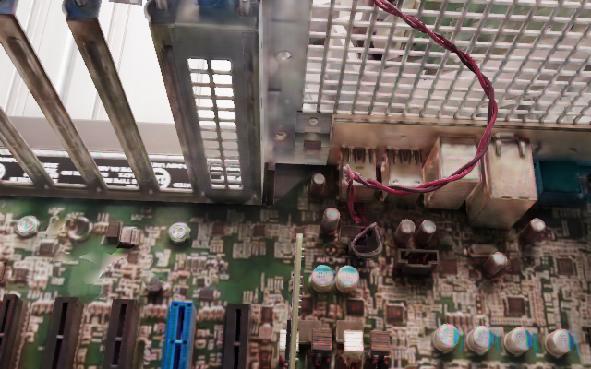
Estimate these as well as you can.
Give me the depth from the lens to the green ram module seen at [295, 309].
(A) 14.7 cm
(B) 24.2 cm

(A)

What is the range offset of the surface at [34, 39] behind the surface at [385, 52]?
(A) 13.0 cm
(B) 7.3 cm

(A)

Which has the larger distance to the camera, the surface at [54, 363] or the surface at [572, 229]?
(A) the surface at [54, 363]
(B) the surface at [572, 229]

(B)

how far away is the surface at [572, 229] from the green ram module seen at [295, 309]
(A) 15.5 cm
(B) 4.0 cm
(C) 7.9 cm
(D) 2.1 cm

(A)

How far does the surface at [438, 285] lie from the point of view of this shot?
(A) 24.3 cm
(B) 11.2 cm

(A)

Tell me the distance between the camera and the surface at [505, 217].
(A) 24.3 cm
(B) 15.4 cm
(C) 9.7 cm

(A)

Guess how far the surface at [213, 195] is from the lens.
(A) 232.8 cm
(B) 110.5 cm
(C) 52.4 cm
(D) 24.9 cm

(D)

